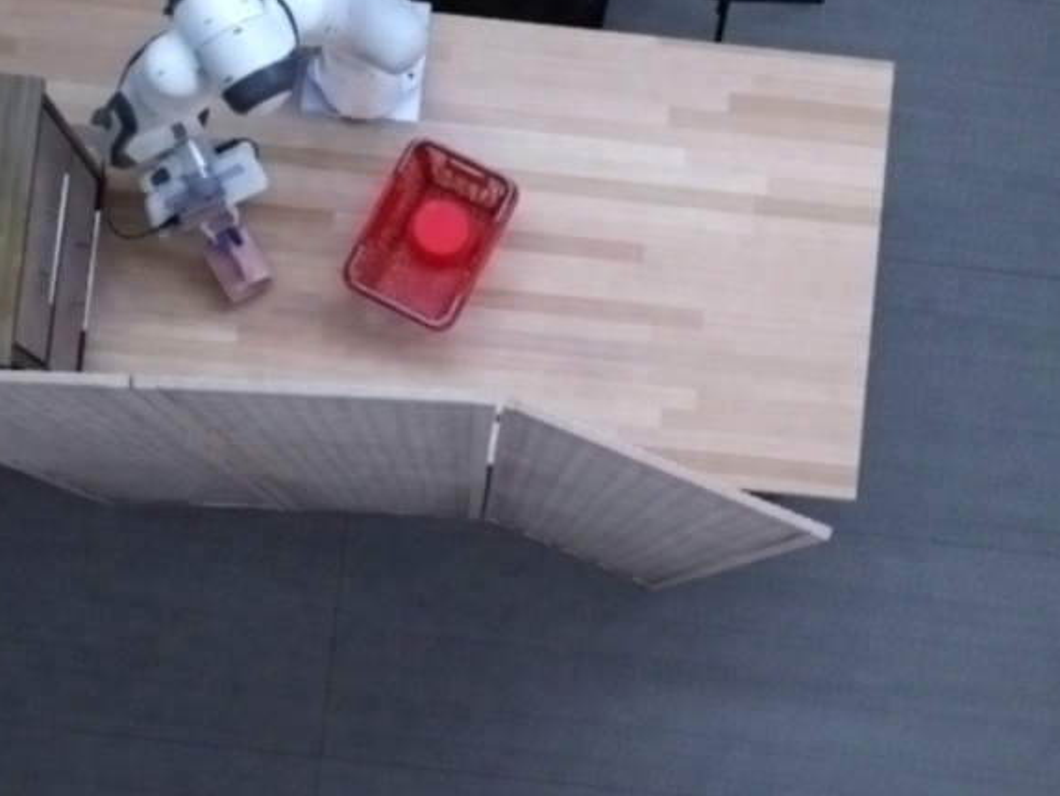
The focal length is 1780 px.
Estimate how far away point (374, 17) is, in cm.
257.9
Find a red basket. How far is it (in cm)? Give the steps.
Location: (419, 150)
Opposite edges: (390, 310), (471, 157)
Apparent size = sqrt((471 - 390)^2 + (310 - 157)^2) = 173 px
Physical size ≈ 28.4 cm
Distance from the camera = focal length * physical size / apparent size = 1780 * 28.4 / 173 = 292.2 cm
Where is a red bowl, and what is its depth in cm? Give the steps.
Location: (448, 239)
Opposite edges: (441, 198), (441, 268)
Apparent size = 268 - 198 = 70 px
Physical size ≈ 11.6 cm
Distance from the camera = focal length * physical size / apparent size = 1780 * 11.6 / 70 = 295.0 cm
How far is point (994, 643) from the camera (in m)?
3.82
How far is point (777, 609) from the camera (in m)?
3.81
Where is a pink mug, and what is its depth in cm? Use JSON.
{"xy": [243, 263], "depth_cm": 289.7}
